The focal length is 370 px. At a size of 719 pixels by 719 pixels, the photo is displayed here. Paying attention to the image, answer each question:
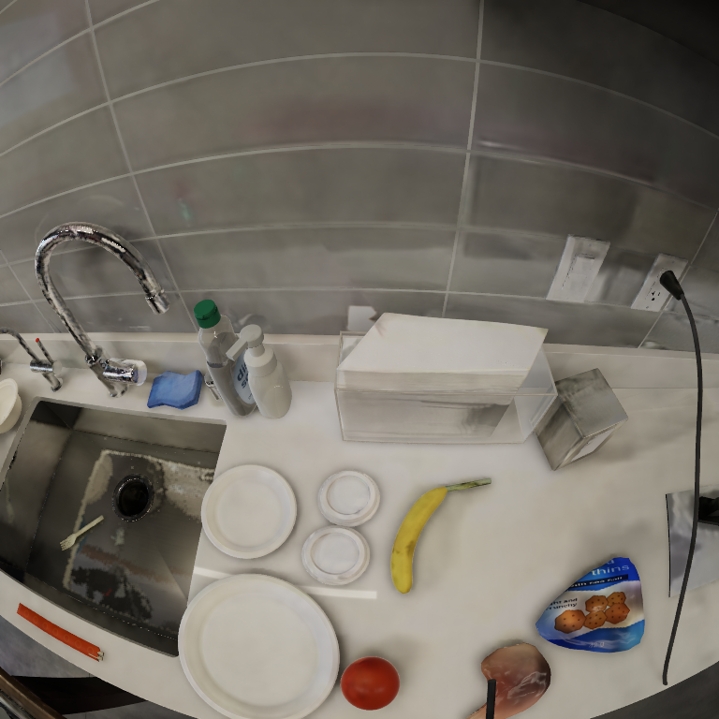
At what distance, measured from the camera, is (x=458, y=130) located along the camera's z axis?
0.325m

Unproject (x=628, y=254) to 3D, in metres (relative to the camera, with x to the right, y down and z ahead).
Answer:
(0.381, -0.149, 0.410)

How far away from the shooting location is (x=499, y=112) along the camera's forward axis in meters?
0.302

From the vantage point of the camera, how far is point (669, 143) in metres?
0.275

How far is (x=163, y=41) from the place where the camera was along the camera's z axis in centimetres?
24.2

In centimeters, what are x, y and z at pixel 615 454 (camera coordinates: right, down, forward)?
(45.8, 17.0, 53.3)

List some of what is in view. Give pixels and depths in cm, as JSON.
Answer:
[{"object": "grey rectangular box", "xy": [578, 429], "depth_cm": 45.4}, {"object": "small white plate", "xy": [254, 519], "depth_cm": 49.8}, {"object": "clear rectangular container", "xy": [376, 420], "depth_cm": 52.4}, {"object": "blue sponge", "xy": [175, 387], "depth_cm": 63.6}, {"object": "red tomato", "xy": [366, 673], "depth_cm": 31.5}, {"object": "large white plate", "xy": [246, 664], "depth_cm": 35.9}]

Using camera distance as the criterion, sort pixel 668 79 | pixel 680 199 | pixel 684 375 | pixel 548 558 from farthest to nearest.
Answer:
pixel 684 375, pixel 548 558, pixel 680 199, pixel 668 79

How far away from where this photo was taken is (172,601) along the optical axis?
1.774 feet

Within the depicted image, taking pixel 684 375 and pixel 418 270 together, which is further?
pixel 684 375

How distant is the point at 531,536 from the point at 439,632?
0.194m

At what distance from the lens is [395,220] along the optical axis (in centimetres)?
42.1

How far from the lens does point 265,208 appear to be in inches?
16.33

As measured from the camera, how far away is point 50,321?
0.598 metres

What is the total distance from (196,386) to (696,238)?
2.869ft

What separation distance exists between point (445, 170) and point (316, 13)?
8.62 inches

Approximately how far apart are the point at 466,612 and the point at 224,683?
34.8 cm

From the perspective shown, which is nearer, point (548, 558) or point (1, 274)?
point (548, 558)
